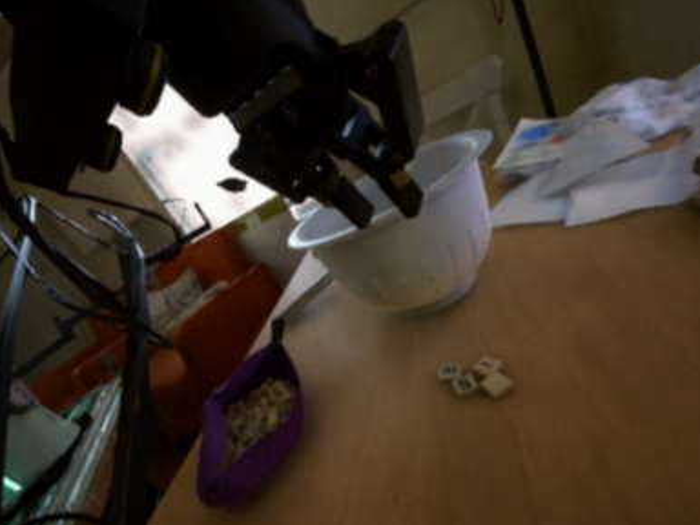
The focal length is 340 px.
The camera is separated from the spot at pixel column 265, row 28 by 0.144 m.
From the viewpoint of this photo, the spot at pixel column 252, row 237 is 1.797 m away.
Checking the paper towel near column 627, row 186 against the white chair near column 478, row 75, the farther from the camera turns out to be the white chair.
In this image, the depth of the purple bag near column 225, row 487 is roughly 0.289 m.
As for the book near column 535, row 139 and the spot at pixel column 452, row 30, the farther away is the spot at pixel column 452, row 30.
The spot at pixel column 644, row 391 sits 0.250 m from the camera.
